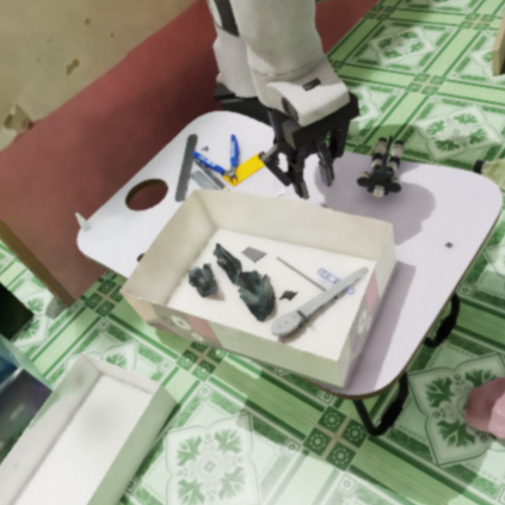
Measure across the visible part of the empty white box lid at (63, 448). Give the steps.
Real size ≈ 21.3 cm
Opposite edges: (28, 425), (125, 491)
Size in pixels = √((125 - 28)² + (491 - 425)²) = 117 px
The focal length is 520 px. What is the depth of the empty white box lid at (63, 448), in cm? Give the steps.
Depth = focal length · real size / size in pixels = 520 · 21.3 / 117 = 94.7 cm
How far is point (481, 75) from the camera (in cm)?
130.4
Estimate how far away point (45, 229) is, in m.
1.048
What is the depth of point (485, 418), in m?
0.761
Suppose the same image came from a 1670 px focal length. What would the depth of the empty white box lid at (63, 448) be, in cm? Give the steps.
Depth = focal length · real size / size in pixels = 1670 · 21.3 / 117 = 304.0 cm
